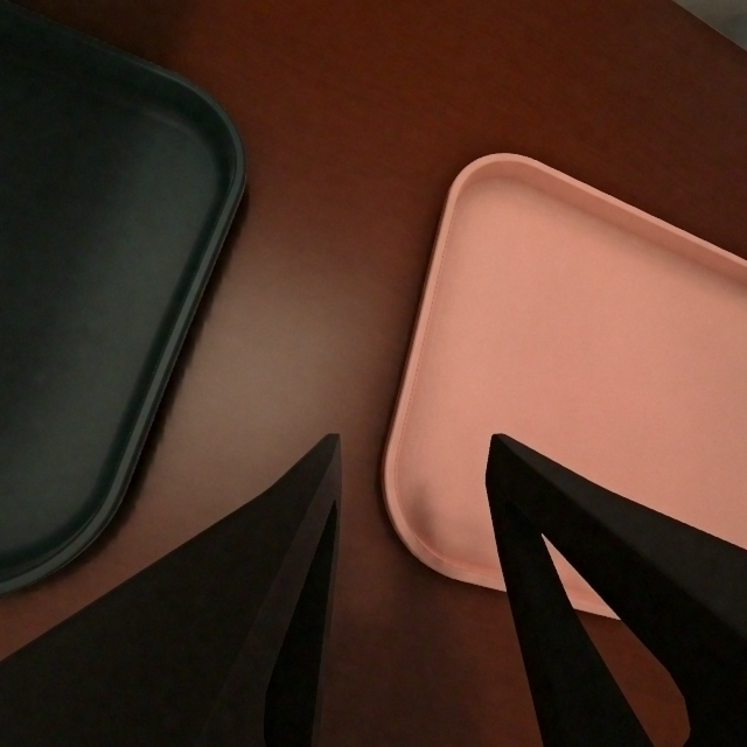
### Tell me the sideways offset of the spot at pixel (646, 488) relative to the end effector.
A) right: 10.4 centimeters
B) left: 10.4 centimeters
A) right: 10.4 centimeters

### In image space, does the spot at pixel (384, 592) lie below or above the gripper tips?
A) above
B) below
B) below

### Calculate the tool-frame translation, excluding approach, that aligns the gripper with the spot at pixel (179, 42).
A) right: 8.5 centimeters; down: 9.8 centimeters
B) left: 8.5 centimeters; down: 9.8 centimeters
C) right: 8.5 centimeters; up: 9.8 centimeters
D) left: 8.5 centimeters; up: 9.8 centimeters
D) left: 8.5 centimeters; up: 9.8 centimeters

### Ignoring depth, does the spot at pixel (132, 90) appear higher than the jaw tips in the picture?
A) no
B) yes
B) yes

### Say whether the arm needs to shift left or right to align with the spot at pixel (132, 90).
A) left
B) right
A) left

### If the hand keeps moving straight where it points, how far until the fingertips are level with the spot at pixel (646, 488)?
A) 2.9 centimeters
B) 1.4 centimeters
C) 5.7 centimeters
C) 5.7 centimeters

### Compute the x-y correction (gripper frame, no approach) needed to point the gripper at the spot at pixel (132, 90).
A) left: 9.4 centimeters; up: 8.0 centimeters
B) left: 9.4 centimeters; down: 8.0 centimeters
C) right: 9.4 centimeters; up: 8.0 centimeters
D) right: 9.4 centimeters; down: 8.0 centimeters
A) left: 9.4 centimeters; up: 8.0 centimeters

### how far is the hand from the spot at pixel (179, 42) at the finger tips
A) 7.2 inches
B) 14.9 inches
A) 7.2 inches

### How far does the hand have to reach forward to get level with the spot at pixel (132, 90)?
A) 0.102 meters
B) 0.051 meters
A) 0.102 meters

